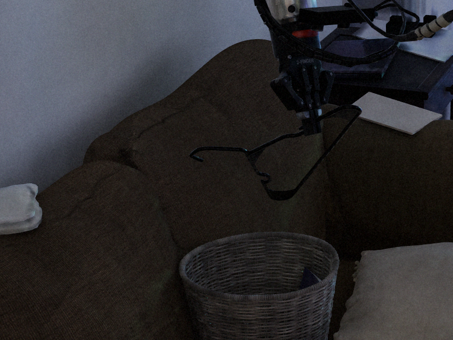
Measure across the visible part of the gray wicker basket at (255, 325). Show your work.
Real span: about 25.2 cm
Opposite edges: (187, 297), (333, 297)
Span in pixels = 333 - 187 = 146 px
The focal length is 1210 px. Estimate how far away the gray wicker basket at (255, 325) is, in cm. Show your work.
Depth = focal length * real span / span in pixels = 1210 * 25.2 / 146 = 208.8 cm
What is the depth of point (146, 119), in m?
2.403
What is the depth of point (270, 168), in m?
2.490
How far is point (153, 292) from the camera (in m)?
2.035
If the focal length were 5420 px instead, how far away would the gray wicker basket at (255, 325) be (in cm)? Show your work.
Depth = focal length * real span / span in pixels = 5420 * 25.2 / 146 = 935.5 cm
